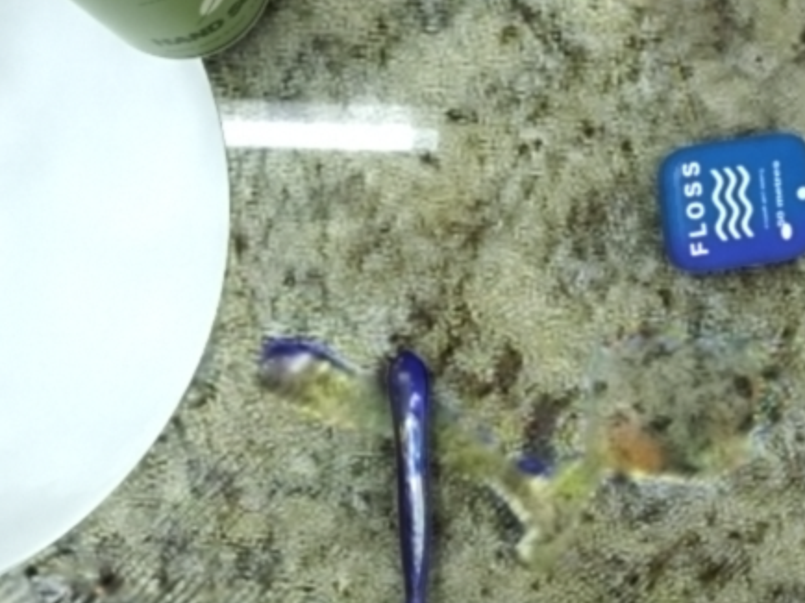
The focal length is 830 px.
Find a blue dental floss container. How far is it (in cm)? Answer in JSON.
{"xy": [750, 182], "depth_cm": 28.7}
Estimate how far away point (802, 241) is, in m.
0.289
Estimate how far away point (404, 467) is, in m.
0.296
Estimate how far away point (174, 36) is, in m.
0.264
